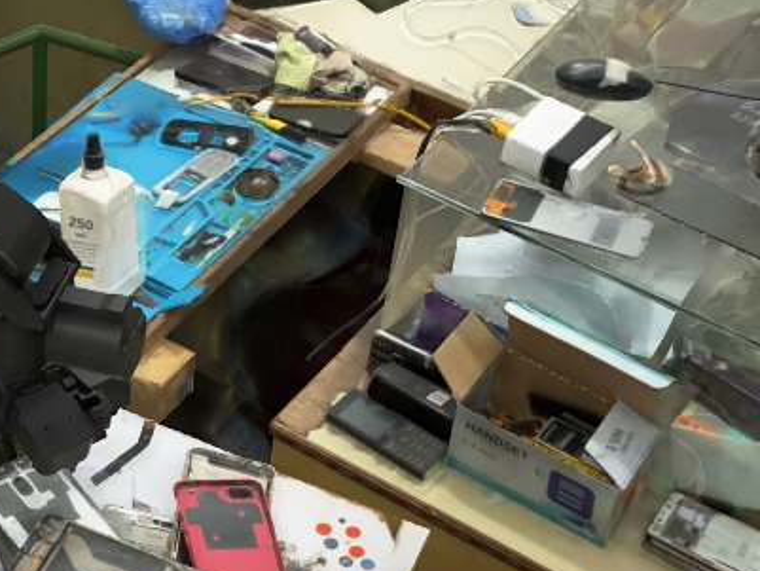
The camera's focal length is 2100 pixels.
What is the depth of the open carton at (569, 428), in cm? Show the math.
Real size ≈ 24.3 cm
Opposite edges: (432, 360), (648, 468)
Size in pixels = sqrt((648 - 432)^2 + (468 - 360)^2) = 241 px
Depth = focal length * real size / size in pixels = 2100 * 24.3 / 241 = 211.7 cm
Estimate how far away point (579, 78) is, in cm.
227.6
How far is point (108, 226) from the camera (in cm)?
233.9
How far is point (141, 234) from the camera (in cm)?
250.7
